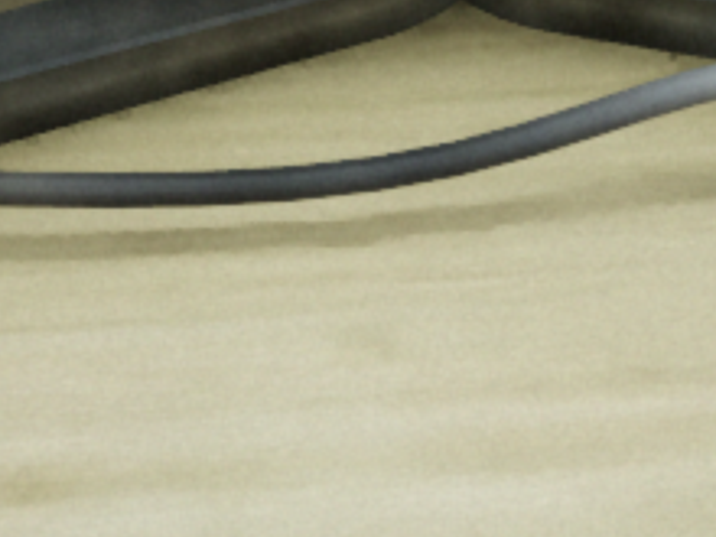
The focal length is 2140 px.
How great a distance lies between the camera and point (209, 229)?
0.356m

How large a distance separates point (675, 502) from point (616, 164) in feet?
0.229

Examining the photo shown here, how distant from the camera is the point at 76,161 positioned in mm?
367

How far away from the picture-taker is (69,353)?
34.0cm

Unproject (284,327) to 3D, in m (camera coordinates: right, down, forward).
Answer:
(-0.012, 0.009, 0.342)

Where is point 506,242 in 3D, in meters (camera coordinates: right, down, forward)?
(0.024, -0.004, 0.353)

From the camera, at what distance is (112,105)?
372 mm

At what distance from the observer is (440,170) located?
345 millimetres

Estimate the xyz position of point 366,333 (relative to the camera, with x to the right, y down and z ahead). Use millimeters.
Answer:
(1, 10, 341)

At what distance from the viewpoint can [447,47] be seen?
1.260 feet

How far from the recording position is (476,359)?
1.107 ft

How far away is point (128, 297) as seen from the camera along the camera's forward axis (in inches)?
13.66

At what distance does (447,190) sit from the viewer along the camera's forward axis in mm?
361
